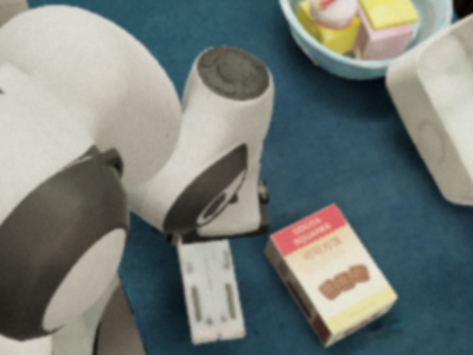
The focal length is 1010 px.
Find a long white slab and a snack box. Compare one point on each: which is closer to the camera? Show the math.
Long white slab: pixel (216, 315), depth ≈ 116.1 cm
Snack box: pixel (318, 244), depth ≈ 127.8 cm
Compare the depths: 116.1 < 127.8
Answer: long white slab
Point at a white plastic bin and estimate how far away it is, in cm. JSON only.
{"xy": [468, 78], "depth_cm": 144.5}
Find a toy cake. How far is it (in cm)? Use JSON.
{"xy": [330, 2], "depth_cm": 140.0}
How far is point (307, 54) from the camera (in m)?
1.479
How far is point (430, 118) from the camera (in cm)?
131.4
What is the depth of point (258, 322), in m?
1.260
